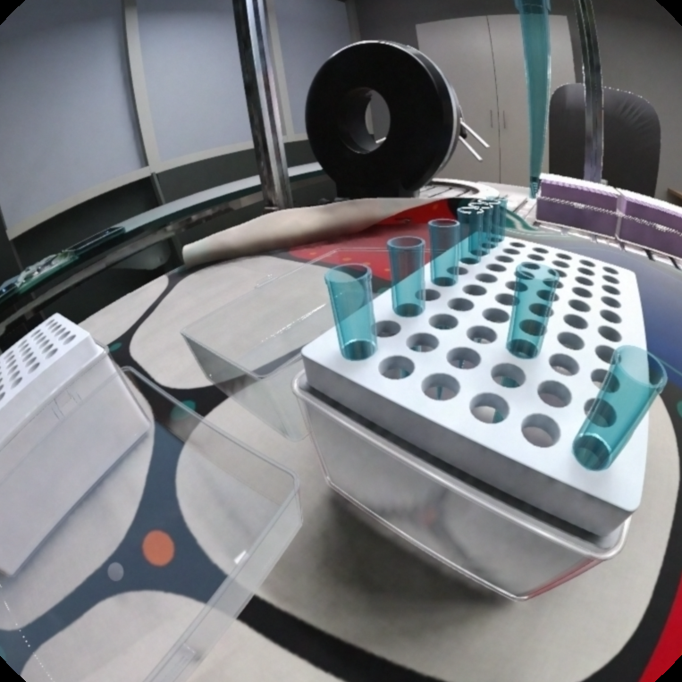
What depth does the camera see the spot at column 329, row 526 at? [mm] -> 94 millimetres.
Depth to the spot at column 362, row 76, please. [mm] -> 318 millimetres.
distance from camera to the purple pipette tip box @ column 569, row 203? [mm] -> 310 millimetres.
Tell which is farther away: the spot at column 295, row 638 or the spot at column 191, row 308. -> The spot at column 191, row 308.
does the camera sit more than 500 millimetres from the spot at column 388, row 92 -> No.
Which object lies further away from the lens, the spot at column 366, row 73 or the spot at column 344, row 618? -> The spot at column 366, row 73.
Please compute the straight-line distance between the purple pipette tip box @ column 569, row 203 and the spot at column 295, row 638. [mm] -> 472 millimetres.
